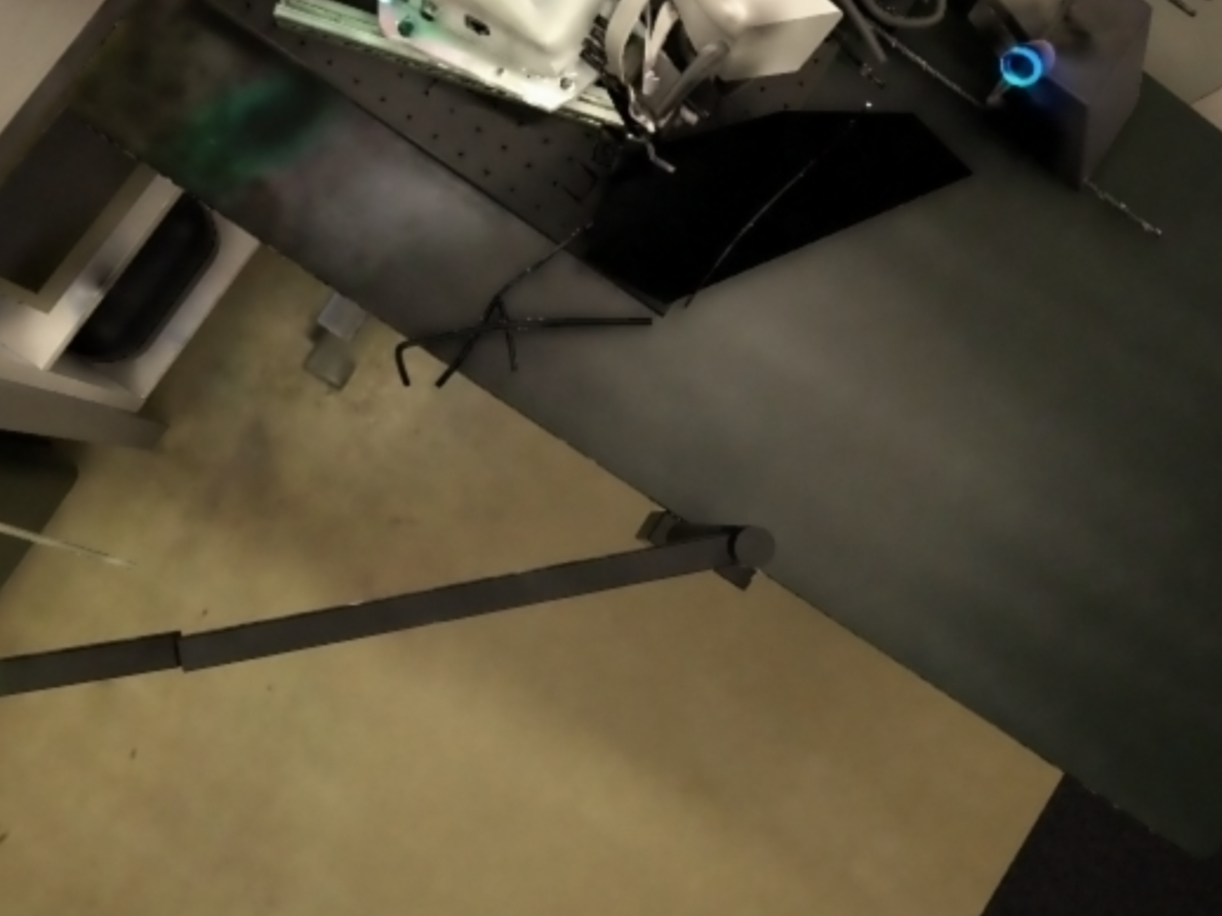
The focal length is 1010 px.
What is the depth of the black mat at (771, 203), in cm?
86.6
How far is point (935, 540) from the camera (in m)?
0.91
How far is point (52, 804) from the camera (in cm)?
167.6
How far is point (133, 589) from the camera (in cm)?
170.3
